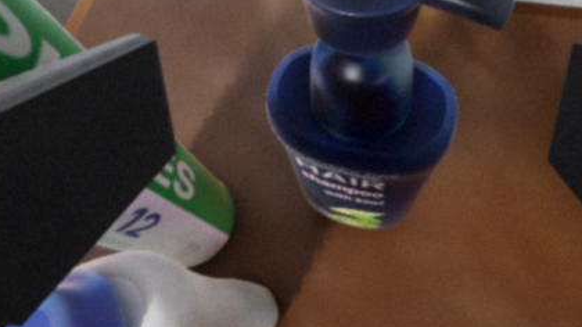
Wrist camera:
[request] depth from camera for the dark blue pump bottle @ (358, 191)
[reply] ~19.6 cm
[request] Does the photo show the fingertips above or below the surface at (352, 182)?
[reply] above
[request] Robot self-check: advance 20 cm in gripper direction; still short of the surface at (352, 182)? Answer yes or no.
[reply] no
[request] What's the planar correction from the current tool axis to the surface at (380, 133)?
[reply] 0.7 cm right, 3.0 cm down
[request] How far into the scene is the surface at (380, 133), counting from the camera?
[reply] ~14.7 cm
